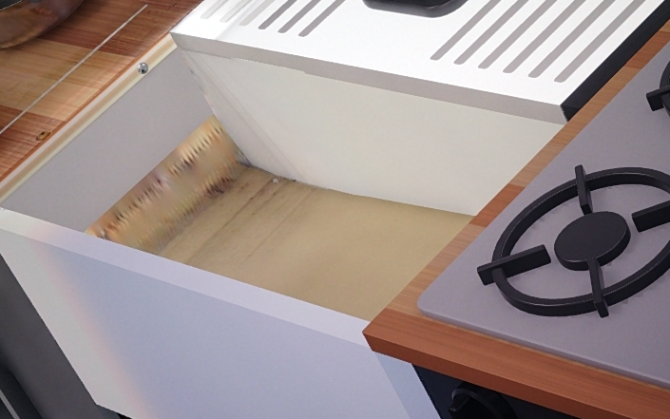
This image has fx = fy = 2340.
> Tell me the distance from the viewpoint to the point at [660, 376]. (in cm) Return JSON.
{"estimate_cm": 93.3}
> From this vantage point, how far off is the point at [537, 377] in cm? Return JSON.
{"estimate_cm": 97.3}
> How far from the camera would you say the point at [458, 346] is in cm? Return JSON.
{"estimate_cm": 101.3}
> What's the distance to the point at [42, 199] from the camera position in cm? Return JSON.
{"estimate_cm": 133.2}
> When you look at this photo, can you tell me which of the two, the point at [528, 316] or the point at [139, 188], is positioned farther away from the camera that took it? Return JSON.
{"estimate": "point at [139, 188]"}
